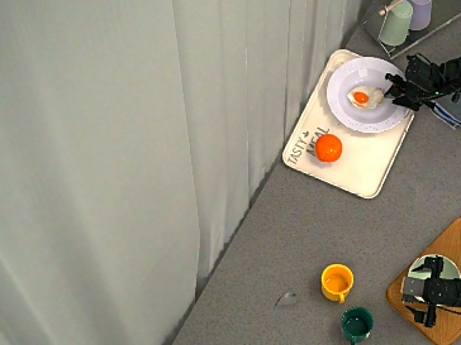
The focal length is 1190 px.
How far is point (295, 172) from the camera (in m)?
3.12
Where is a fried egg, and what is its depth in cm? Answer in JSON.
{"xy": [372, 97], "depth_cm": 319.6}
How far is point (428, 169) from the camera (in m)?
3.15
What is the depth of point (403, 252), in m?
3.06
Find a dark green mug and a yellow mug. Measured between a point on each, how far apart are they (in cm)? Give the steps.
Dark green mug: at (351, 319), depth ≈ 297.9 cm
Yellow mug: at (333, 286), depth ≈ 300.7 cm
Gap across the image ≈ 9.2 cm
Depth gap = 300.7 − 297.9 = 2.8 cm
Total distance = √(gap across the image² + depth gap²) = √(9.2² + 2.8²) = 9.6 cm
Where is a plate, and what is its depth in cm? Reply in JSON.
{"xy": [342, 106], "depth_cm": 317.0}
